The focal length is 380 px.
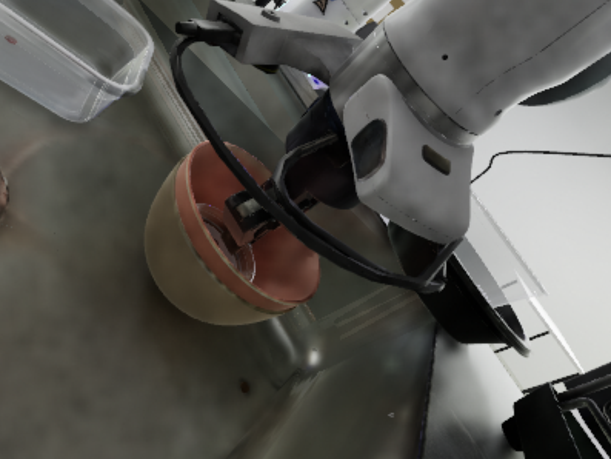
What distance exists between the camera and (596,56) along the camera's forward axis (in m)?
0.165

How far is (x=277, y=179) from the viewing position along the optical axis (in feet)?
0.575

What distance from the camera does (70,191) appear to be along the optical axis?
0.279 m

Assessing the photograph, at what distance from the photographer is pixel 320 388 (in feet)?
1.103

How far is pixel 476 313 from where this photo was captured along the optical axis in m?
0.297

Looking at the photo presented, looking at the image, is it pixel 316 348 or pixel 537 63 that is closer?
pixel 537 63

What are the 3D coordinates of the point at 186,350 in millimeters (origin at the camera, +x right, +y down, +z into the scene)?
(-92, 86, 297)

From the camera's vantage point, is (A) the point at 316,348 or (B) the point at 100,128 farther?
(A) the point at 316,348

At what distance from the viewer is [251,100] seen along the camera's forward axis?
396 millimetres

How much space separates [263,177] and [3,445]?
9.99 inches

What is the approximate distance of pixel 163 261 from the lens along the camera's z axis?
0.850 ft

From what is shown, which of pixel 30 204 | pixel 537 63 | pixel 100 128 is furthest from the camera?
pixel 100 128

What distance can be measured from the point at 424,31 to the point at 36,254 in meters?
0.263

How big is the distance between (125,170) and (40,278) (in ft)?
0.439

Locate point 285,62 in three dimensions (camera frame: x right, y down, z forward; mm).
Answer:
(-14, -107, 224)

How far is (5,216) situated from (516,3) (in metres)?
0.306

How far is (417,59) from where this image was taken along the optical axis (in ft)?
0.581
